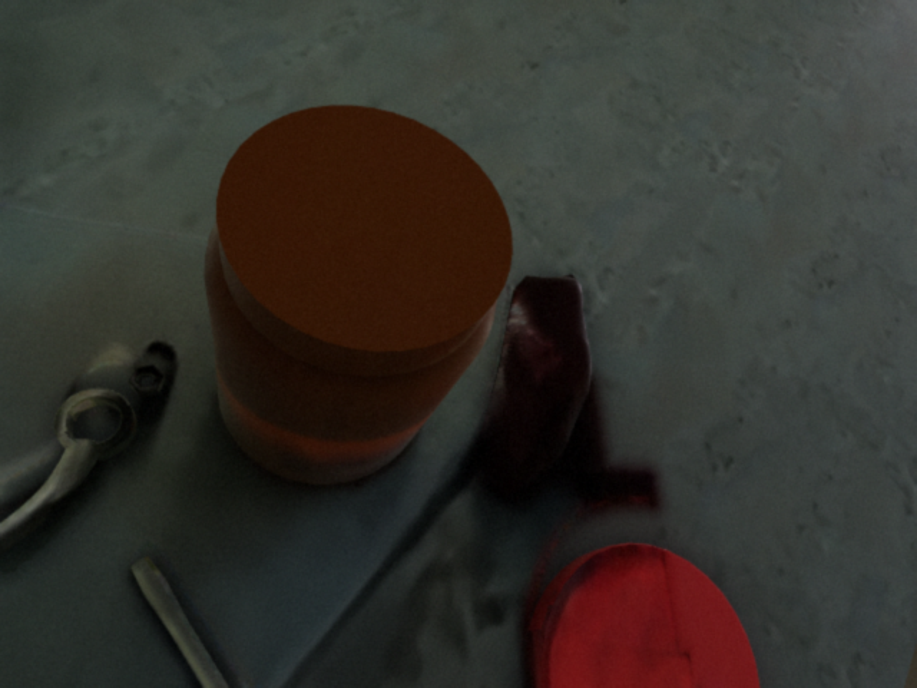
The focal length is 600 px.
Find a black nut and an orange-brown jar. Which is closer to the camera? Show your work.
Black nut: at (158, 383), depth ≈ 25.5 cm
Orange-brown jar: at (330, 271), depth ≈ 16.0 cm
Compare the depths: 16.0 < 25.5
Closer to the camera: orange-brown jar
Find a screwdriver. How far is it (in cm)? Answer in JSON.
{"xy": [197, 651], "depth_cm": 21.8}
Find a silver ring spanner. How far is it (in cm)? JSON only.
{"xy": [16, 529], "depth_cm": 20.7}
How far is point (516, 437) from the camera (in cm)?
28.2
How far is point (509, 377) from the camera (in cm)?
30.2
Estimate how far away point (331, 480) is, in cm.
25.4
